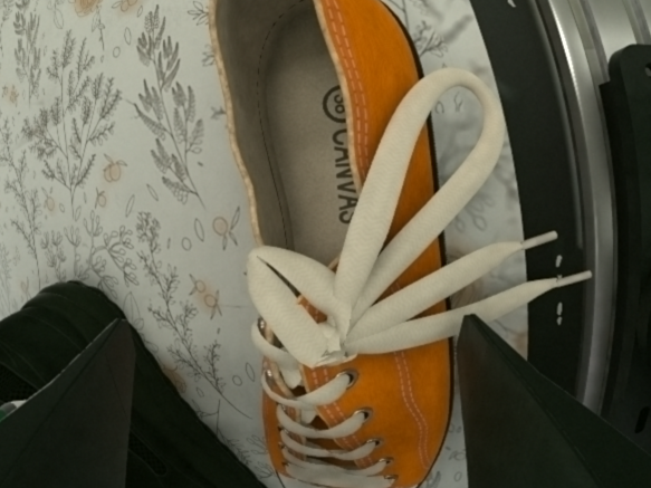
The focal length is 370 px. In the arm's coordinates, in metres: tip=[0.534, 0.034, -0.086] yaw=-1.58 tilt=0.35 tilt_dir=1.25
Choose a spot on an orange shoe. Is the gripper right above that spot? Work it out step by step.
Orange shoe: at (294, 35)
Where the gripper would land: (312, 344)
Gap right in the picture: about -0.021 m
Gap up in the picture: about 0.101 m
Picture right, in the arm's axes = (cos(yaw), sin(yaw)) = (cos(-1.58), sin(-1.58)) = (-0.009, -1.000)
Picture up, in the arm's axes = (-sin(yaw), cos(yaw)) = (1.000, -0.009)
Move = gap right * picture right + gap up * picture up = -0.021 * (-0.009, -1.000) + 0.101 * (1.000, -0.009) = (0.101, 0.020) m
New position = tip + move = (0.534, 0.034) + (0.101, 0.020) = (0.635, 0.054) m
Length of the move = sqrt(0.101^2 + 0.020^2) = 0.103 m
Lined up (within 0.02 m)? 0.103 >= 0.02, so no
